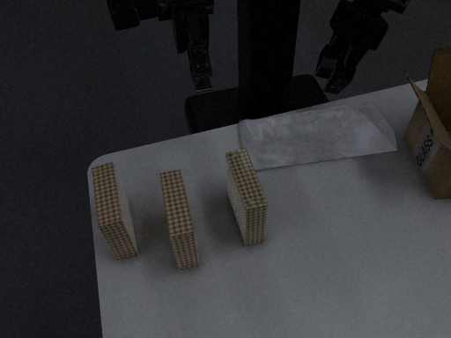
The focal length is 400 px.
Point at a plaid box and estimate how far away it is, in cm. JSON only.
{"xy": [245, 197], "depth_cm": 52.2}
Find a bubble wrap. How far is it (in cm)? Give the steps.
Position in the image: (364, 125)
Edge pixels: (241, 145), (389, 124)
Span in the image = sqrt((389 - 241)**2 + (145 - 124)**2) = 149 px
Physical span ~ 27.1 cm
Distance = focal length * physical span / span in the image = 400 * 27.1 / 149 = 72.8 cm
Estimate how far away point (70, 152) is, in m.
1.799
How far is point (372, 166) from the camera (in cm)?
67.6
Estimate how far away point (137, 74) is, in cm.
213.3
